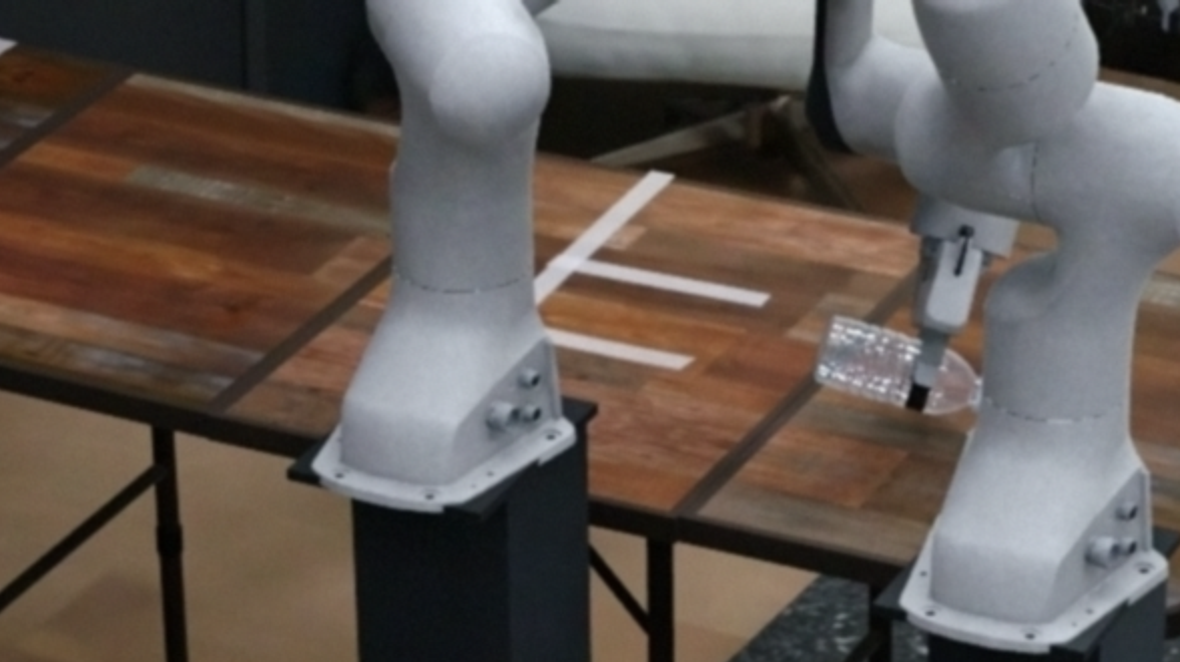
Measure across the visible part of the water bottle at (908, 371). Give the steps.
True size ≈ 13.8 cm
Edge pixels: (820, 347), (977, 391)
Size in pixels = √((977 − 820)² + (391 − 347)²) = 163 px
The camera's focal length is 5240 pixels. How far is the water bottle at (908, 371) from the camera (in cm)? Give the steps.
Distance from the camera = focal length × true size ÷ size in pixels = 5240 × 13.8 ÷ 163 = 443.6 cm
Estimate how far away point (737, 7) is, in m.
5.964
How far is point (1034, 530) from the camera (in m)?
3.861
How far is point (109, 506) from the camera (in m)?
5.173
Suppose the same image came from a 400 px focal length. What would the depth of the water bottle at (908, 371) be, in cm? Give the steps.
Distance from the camera = focal length × true size ÷ size in pixels = 400 × 13.8 ÷ 163 = 33.9 cm
